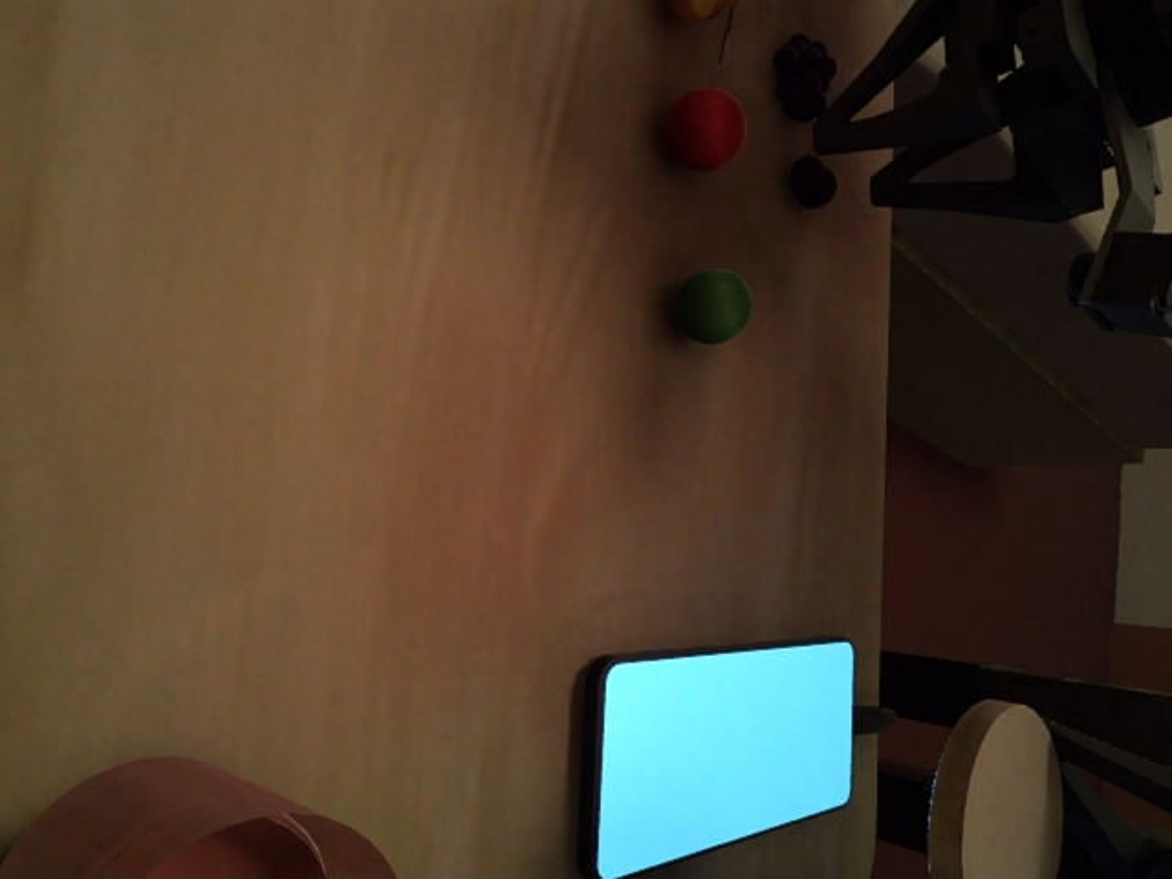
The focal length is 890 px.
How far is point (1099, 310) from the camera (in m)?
0.282
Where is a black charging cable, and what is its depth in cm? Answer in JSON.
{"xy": [867, 716], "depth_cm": 40.5}
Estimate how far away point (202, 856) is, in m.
0.187
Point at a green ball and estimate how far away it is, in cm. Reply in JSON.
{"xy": [704, 293], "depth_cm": 31.7}
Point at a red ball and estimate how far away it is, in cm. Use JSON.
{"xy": [704, 121], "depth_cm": 31.5}
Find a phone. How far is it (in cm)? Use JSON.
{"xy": [702, 773], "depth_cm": 32.3}
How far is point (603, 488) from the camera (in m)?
0.308
